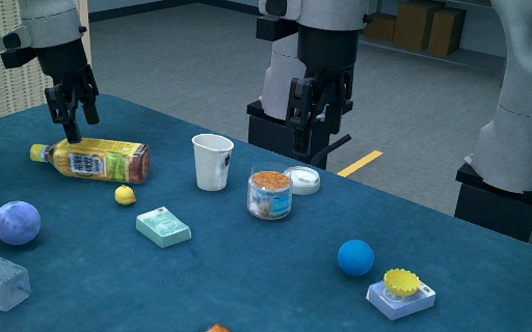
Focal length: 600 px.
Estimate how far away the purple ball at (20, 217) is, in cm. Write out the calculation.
Real size: about 6.1 cm
Opposite edges: (20, 201), (20, 244)
Apparent size = 244 - 201 = 43 px
Distance = focal length * real size / apparent size = 600 * 6.1 / 43 = 85.1 cm
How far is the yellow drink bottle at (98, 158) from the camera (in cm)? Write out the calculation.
Real size: about 19.1 cm
Opposite edges: (40, 153), (149, 164)
Apparent size = sqrt((149 - 40)^2 + (164 - 153)^2) = 110 px
Distance = focal length * real size / apparent size = 600 * 19.1 / 110 = 104.2 cm
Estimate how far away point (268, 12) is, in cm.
74.1
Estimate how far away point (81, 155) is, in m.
1.040
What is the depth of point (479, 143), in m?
1.148
